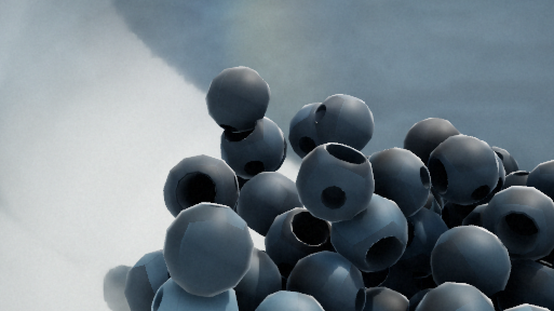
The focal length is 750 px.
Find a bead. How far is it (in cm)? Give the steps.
Position in the image: (233, 106)
Edges: (215, 121), (260, 76)
Apparent span = √((260 - 215)² + (121 - 76)²) = 64 px
Real span ≈ 1.7 cm
Distance = focal length · real span / apparent span = 750 · 1.7 / 64 = 19.9 cm
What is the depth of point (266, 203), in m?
0.188
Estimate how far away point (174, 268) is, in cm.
14.1
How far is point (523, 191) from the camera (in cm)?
17.4
